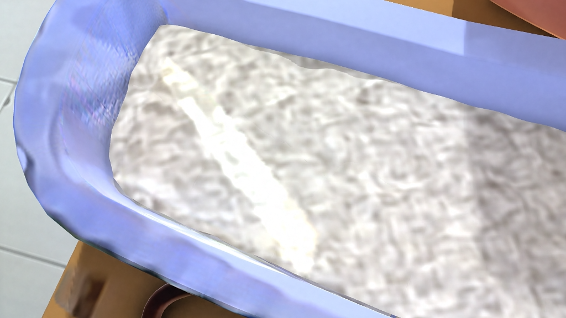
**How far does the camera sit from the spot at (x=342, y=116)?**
About 252 mm.

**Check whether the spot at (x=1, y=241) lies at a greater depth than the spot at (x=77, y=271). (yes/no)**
yes

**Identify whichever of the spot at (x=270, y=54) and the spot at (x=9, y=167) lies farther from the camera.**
The spot at (x=9, y=167).

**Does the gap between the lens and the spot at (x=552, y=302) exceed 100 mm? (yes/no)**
yes

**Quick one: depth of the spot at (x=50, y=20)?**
About 245 mm from the camera.

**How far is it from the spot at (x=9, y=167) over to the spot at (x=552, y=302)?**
Approximately 1080 mm.

